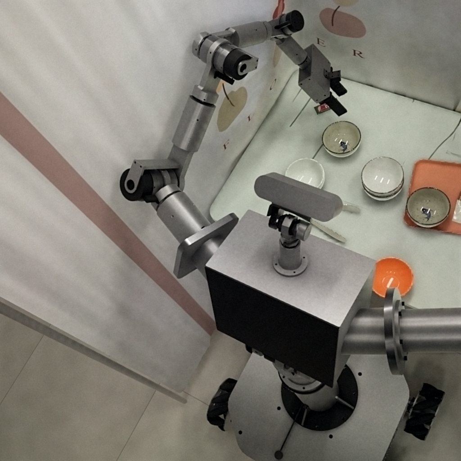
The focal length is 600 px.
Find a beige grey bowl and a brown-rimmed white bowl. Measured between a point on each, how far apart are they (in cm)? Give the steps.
Beige grey bowl: at (350, 135), depth ≈ 182.1 cm
Brown-rimmed white bowl: at (375, 176), depth ≈ 172.2 cm
Difference in the image plane ≈ 14.3 cm
Depth difference = 182.1 − 172.2 = 9.9 cm
Total distance = √(difference in the image plane² + depth difference²) = √(14.3² + 9.9²) = 17.4 cm
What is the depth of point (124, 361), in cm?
177.3
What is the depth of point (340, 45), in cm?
178.6
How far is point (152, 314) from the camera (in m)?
1.82
